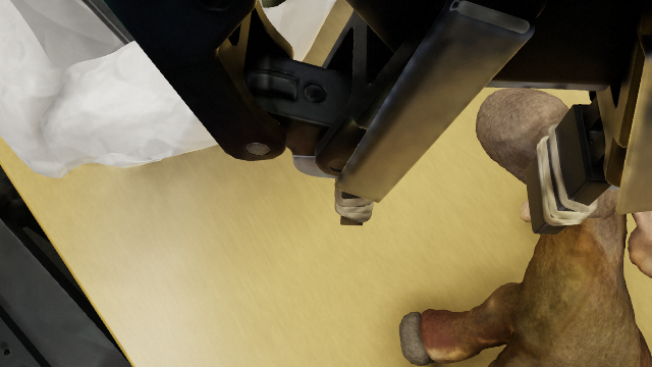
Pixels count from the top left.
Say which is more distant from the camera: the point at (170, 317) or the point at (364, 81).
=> point at (170, 317)
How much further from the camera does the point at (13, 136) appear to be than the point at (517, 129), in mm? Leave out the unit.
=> 62
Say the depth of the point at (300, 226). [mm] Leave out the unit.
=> 349
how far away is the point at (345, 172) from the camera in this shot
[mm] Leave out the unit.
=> 113
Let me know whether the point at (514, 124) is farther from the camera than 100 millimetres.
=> yes
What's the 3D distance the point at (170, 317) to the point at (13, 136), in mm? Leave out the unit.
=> 140
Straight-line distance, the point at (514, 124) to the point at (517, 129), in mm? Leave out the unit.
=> 2
